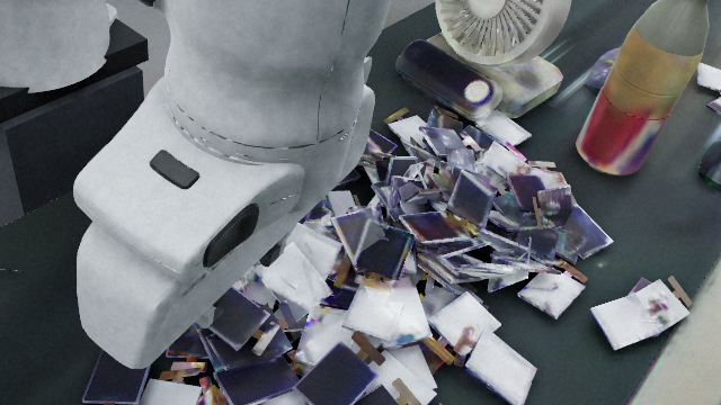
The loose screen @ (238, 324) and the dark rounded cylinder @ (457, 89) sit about 346 mm from each other.
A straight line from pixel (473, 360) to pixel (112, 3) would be 1997 mm long.
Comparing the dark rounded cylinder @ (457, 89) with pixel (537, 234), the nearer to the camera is pixel (537, 234).
